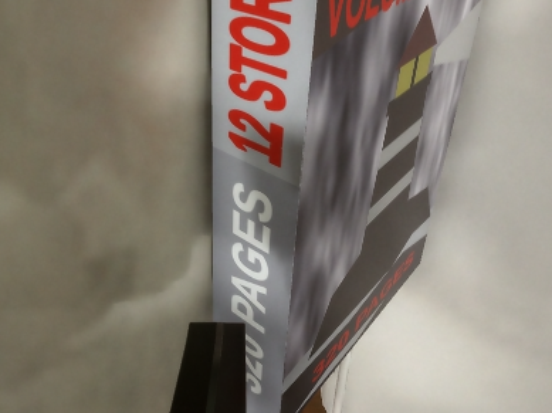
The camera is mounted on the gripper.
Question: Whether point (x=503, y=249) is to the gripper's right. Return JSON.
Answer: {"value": true}

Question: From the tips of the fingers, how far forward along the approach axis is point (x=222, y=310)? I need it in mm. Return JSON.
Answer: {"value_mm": 54}

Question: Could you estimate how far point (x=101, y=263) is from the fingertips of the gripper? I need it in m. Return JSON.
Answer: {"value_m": 0.03}

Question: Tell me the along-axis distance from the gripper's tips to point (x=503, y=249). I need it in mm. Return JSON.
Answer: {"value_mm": 117}

